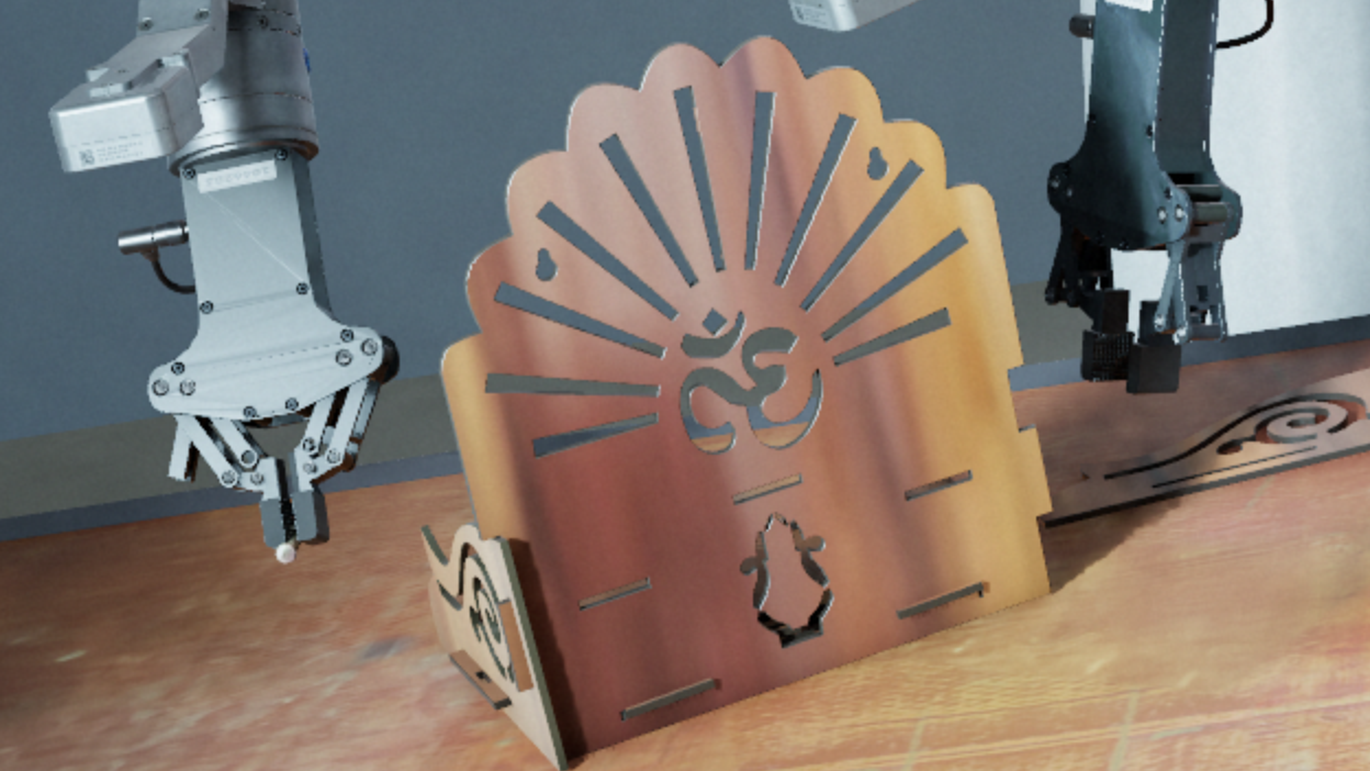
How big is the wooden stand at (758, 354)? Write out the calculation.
Real span ~ 19.8 cm
Edge pixels: (461, 464), (1005, 264)
Span in pixels = sqrt((1005 - 461)**2 + (464 - 264)**2) = 580 px
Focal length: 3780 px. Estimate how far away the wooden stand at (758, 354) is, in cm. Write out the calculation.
Distance from the camera = focal length * real span / span in pixels = 3780 * 19.8 / 580 = 129.0 cm
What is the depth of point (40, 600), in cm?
154.8
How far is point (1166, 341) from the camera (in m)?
1.368
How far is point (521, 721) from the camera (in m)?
1.296
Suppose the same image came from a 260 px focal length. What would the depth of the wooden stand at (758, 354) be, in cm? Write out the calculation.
Distance from the camera = focal length * real span / span in pixels = 260 * 19.8 / 580 = 8.9 cm
